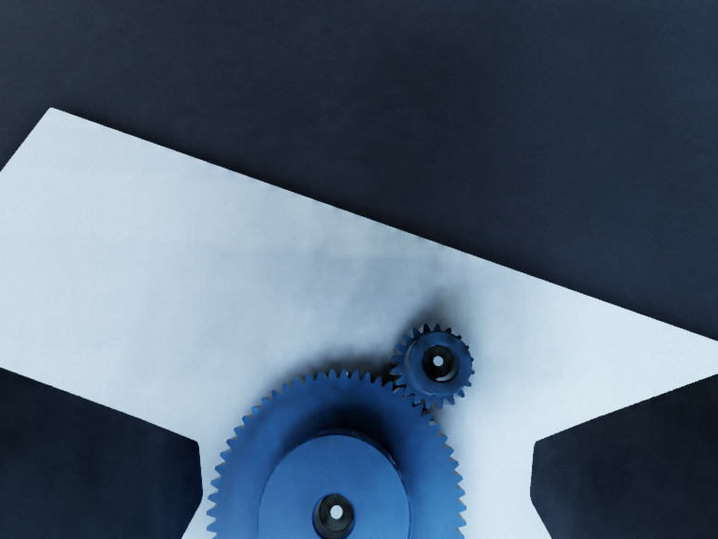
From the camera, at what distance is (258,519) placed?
0.267ft

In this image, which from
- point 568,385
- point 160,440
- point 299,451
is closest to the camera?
point 160,440

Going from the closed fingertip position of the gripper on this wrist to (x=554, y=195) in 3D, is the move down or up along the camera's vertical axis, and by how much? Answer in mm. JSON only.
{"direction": "up", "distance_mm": 62}

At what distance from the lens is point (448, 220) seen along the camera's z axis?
0.132 m

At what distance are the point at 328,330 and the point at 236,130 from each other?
8.4 cm

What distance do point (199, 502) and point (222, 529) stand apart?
2.9cm

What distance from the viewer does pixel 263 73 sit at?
0.152m

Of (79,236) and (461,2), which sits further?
(461,2)

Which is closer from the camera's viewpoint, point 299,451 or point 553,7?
point 299,451

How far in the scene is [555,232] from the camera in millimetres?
130

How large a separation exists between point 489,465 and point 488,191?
3.45 inches

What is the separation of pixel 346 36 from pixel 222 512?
0.555 feet

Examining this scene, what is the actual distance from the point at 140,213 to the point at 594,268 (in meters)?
0.151

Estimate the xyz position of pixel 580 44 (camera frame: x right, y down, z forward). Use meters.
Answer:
(0.091, -0.093, 0.156)

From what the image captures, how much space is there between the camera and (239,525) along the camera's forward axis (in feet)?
0.296

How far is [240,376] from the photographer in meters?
0.110

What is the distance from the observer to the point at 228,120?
0.145m

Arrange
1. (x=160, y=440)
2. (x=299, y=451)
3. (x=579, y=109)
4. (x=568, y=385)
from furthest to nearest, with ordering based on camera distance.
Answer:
(x=579, y=109) → (x=568, y=385) → (x=299, y=451) → (x=160, y=440)

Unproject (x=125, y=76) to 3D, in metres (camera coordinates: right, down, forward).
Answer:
(-0.091, -0.076, 0.152)

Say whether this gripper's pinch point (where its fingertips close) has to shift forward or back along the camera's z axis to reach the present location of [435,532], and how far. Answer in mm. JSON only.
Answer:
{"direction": "forward", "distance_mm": 21}

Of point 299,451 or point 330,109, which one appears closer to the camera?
point 299,451

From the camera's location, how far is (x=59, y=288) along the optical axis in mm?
119

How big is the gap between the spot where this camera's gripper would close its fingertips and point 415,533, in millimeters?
36

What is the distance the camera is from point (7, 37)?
0.158 metres

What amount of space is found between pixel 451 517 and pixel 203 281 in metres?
0.094

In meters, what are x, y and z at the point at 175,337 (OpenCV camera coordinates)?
(-0.054, 0.020, 0.114)

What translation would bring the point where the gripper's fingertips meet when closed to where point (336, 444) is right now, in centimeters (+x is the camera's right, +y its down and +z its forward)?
(-0.6, 0.4, 1.7)
